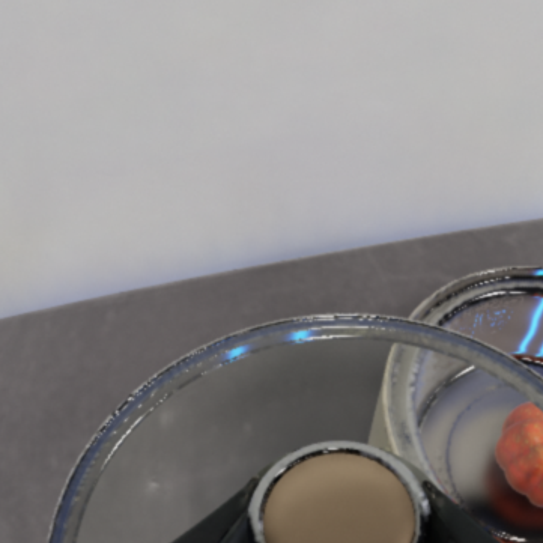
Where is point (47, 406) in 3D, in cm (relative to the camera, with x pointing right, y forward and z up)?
(-24.2, 40.3, -13.7)

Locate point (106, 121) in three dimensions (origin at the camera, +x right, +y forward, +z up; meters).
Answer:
(-0.170, 0.399, 0.149)

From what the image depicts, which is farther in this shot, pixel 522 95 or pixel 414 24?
pixel 522 95

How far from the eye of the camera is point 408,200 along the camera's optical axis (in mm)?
513

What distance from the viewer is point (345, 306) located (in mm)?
465

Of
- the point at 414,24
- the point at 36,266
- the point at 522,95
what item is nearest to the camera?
the point at 414,24

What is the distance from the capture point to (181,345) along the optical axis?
45.0cm

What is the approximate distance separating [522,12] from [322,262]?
15.20 inches

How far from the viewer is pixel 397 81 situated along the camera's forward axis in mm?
413

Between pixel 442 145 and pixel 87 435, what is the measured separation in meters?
0.496

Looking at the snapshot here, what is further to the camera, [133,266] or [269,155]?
[133,266]

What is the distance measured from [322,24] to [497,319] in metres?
0.312

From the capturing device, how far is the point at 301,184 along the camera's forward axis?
0.479 metres

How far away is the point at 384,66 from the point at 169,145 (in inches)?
9.20

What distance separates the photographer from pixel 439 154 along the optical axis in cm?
47.5

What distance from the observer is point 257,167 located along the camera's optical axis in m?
0.459

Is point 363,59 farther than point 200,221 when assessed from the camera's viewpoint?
No

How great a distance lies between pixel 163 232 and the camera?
0.491m

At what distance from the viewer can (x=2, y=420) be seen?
39.3 cm

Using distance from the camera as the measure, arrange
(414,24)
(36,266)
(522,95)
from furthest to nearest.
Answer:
(36,266)
(522,95)
(414,24)

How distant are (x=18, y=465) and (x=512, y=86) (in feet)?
2.216

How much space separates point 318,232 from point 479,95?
0.255 m

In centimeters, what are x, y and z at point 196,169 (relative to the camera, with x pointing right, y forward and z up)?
(-8.2, 44.9, 10.8)
